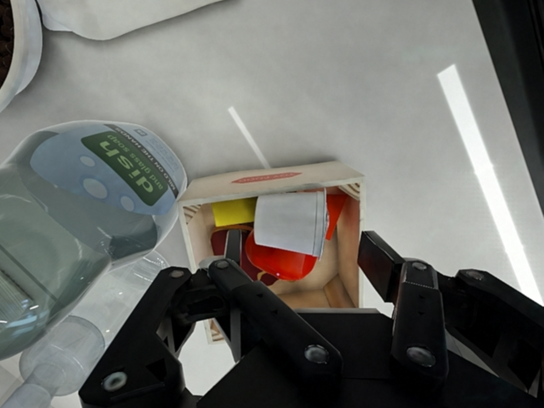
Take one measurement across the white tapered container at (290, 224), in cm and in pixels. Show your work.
Actual size ≈ 4.8 cm
Edges: (253, 224), (328, 224)
Size in pixels = 328 - 253 = 75 px
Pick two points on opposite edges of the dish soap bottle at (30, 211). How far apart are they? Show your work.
Actual size ≈ 6.3 cm
Edges: (3, 161), (80, 302)
Size in pixels = sqrt((80 - 3)^2 + (302 - 161)^2) = 161 px
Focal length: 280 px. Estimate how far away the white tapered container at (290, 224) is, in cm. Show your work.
Distance from the camera = focal length * actual size / size in pixels = 280 * 4.8 / 75 = 17.9 cm
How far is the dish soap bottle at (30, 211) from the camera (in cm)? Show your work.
Distance from the camera = focal length * actual size / size in pixels = 280 * 6.3 / 161 = 11.0 cm
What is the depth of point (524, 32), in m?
0.24
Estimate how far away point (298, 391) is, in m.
0.07
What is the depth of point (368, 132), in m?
0.24
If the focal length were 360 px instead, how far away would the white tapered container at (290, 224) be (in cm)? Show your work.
Distance from the camera = focal length * actual size / size in pixels = 360 * 4.8 / 75 = 23.0 cm
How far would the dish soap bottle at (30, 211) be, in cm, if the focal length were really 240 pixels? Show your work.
Distance from the camera = focal length * actual size / size in pixels = 240 * 6.3 / 161 = 9.4 cm
